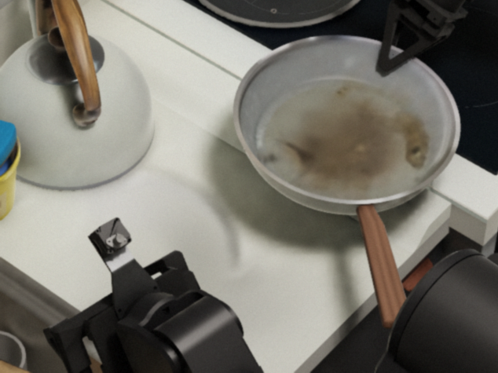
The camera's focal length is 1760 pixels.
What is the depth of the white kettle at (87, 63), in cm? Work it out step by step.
Real size ~ 15.1 cm
Endpoints: (4, 63), (135, 63)
Apparent size = 135 - 4 = 131 px
Distance = focal length * real size / apparent size = 1760 * 15.1 / 131 = 202.9 cm
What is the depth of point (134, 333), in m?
1.498
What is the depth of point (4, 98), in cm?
200.2
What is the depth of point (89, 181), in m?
2.019
